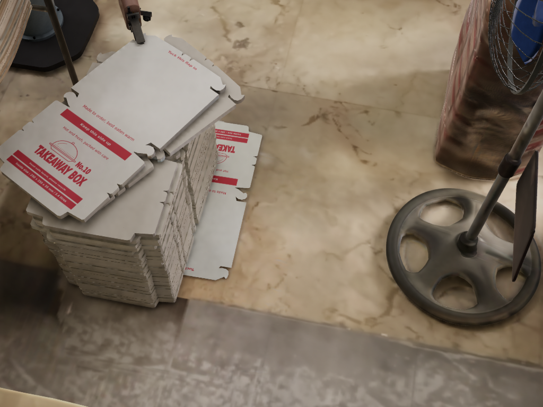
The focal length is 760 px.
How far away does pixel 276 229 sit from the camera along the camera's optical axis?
2566mm

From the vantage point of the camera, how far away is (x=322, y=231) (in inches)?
100.92

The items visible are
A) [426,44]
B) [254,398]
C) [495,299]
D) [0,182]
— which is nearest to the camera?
[254,398]

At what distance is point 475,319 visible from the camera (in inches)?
92.94

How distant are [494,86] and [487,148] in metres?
0.349

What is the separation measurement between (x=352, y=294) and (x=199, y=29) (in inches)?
51.09

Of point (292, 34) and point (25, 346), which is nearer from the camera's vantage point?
point (25, 346)

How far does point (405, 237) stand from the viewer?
255.4 centimetres

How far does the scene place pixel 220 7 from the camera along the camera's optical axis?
3133 millimetres

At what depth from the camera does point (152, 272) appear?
2.250 metres

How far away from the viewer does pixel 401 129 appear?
2.801m

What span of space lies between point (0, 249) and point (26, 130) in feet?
1.722

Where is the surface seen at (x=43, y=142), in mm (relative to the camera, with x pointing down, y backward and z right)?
(-175, -2170, -651)

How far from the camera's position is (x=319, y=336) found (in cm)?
236.1

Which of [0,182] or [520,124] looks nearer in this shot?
[520,124]

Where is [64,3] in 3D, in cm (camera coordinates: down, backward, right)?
(-81.2, -308.6, -83.8)

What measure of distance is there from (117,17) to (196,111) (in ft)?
3.554
